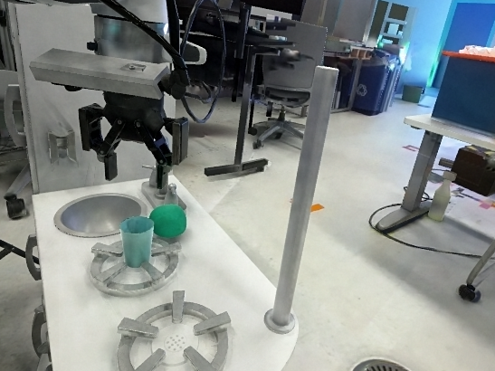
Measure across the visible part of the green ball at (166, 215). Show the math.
Actual size ≈ 6.2 cm
Edges: (163, 204), (173, 237)
Apparent size = sqrt((173 - 163)^2 + (237 - 204)^2) = 34 px
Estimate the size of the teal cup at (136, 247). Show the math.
Actual size ≈ 7.9 cm
Edges: (136, 216), (136, 267)
Apparent size = 267 - 216 = 51 px
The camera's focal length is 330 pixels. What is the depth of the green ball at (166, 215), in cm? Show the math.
Depth = focal length * actual size / apparent size = 330 * 6.2 / 34 = 60.2 cm
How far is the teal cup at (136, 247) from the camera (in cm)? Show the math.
Depth = focal length * actual size / apparent size = 330 * 7.9 / 51 = 51.1 cm
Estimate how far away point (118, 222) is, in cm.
72.2
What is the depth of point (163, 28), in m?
0.393
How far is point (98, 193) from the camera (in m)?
0.731
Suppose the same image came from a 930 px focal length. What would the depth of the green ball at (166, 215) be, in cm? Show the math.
Depth = focal length * actual size / apparent size = 930 * 6.2 / 34 = 169.6 cm
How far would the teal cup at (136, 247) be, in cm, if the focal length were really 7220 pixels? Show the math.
Depth = focal length * actual size / apparent size = 7220 * 7.9 / 51 = 1118.4 cm
